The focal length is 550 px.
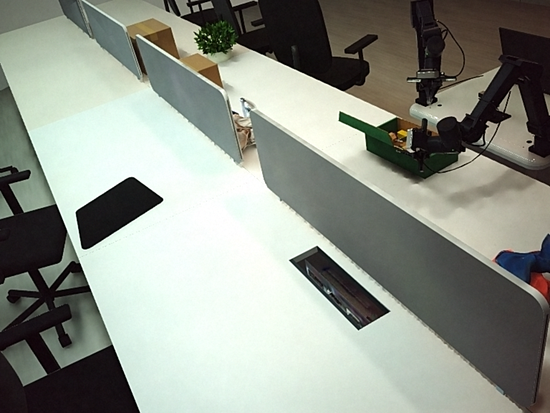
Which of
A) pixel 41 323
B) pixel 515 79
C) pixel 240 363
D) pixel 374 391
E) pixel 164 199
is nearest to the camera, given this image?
pixel 374 391

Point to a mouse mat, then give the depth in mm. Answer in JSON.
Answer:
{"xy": [106, 222], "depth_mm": 2071}

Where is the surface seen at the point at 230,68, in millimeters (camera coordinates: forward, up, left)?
(3232, 816, 261)

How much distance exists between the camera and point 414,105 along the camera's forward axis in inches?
94.89

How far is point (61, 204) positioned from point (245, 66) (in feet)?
4.744

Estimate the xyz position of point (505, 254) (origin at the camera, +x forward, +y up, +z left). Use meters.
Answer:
(1.436, -0.125, -0.605)

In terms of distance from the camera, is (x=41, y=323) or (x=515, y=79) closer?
(x=515, y=79)

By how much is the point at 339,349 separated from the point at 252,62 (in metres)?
2.259

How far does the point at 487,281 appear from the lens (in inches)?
42.33

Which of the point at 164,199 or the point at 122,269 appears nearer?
the point at 122,269

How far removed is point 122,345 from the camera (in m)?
1.528

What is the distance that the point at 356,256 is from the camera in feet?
5.176

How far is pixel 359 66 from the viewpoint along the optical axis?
3598mm

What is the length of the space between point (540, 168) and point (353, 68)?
6.209 feet

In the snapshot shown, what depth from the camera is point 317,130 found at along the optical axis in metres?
2.377

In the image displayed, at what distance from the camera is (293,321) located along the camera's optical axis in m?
1.485

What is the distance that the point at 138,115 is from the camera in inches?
113.85

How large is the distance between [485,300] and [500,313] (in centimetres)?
4.1

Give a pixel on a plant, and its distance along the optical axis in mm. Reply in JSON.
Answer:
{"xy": [225, 49], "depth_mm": 3261}

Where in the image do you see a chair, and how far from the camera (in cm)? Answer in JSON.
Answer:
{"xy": [45, 245], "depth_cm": 249.9}
